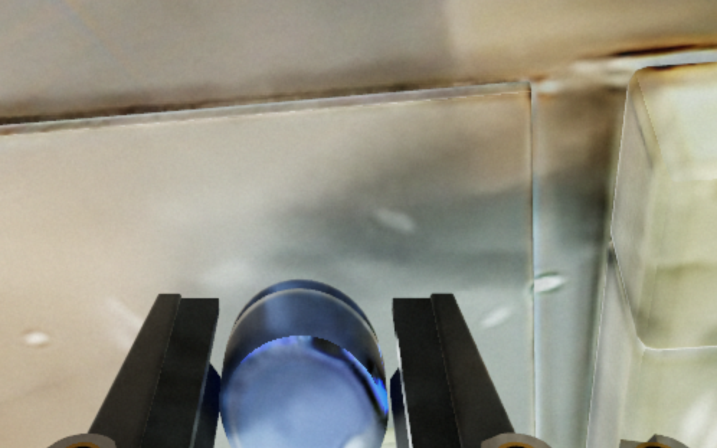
i need the depth for the surface at (238, 280)
Answer: 233mm
Give me the range from the camera to the surface at (434, 317).
Answer: 203mm
Estimate the camera's range to the surface at (121, 144).
Answer: 205mm
From this vantage point, how far off is the surface at (485, 182)?
Answer: 214mm
Farther one, the surface at (69, 131) or the surface at (507, 321)?
Answer: the surface at (507, 321)
Report the point-to-point distance between the surface at (507, 321) and the surface at (400, 218).
Answer: 42mm
